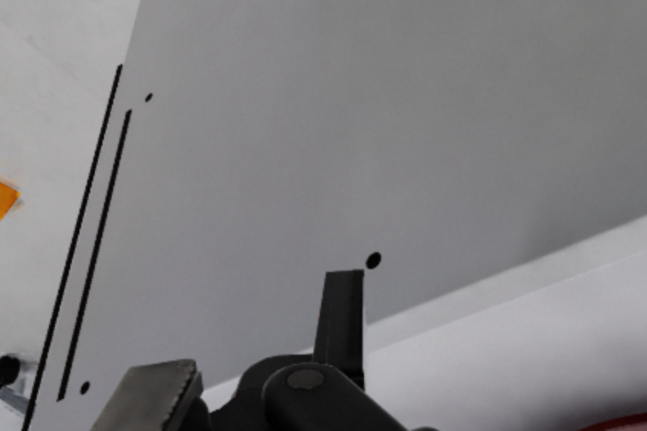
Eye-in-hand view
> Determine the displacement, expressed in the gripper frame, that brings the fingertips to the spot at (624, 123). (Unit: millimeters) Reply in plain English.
25 mm to the right, 17 mm up and 58 mm forward.
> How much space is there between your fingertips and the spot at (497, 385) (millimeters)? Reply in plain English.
About 99 mm straight-line.
